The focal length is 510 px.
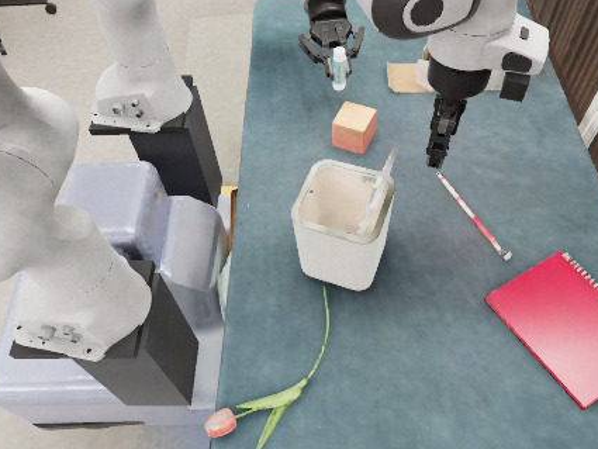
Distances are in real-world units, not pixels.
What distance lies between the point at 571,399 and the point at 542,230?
0.971 ft

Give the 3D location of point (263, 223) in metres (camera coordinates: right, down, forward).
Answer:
(-0.066, -0.003, 0.956)

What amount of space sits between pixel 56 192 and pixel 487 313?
658 mm

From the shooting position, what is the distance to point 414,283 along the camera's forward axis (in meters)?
0.868

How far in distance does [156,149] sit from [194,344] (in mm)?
449

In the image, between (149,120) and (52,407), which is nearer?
(149,120)

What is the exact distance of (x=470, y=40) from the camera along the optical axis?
1.776 feet

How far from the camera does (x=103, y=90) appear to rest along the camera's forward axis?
1067mm

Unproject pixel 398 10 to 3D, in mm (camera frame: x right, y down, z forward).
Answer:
(94, -200, 474)

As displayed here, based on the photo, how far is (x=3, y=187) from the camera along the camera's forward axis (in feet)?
1.737

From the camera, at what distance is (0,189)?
52.7cm

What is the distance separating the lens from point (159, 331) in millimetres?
905

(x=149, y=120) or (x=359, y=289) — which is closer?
(x=359, y=289)

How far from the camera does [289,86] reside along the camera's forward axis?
46.01 inches

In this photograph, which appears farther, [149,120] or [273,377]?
[149,120]

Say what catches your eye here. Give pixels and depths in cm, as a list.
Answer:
- white trash bin (353, 201): 88.4 cm
- tulip (228, 424): 72.8 cm

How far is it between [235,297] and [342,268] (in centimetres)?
19.4

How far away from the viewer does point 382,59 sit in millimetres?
1204
